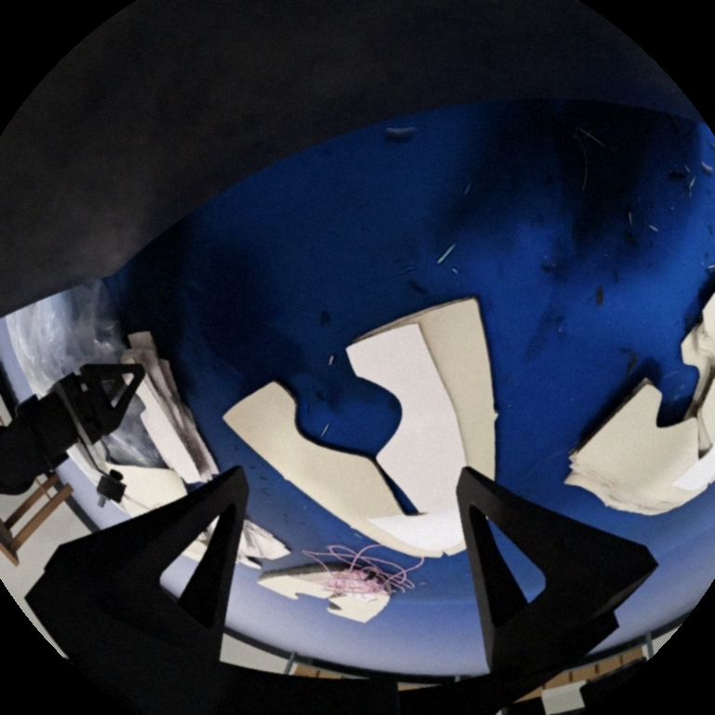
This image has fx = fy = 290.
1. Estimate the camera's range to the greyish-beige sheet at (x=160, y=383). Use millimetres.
266 millimeters.
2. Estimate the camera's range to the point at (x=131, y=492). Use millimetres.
370 millimeters.
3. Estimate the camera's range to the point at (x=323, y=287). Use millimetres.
194 millimeters.
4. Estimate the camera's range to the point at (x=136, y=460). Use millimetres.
378 millimeters.
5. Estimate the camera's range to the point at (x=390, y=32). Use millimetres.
41 millimeters.
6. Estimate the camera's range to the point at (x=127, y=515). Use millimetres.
688 millimeters.
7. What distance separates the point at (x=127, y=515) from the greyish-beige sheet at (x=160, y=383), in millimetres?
907 millimeters.
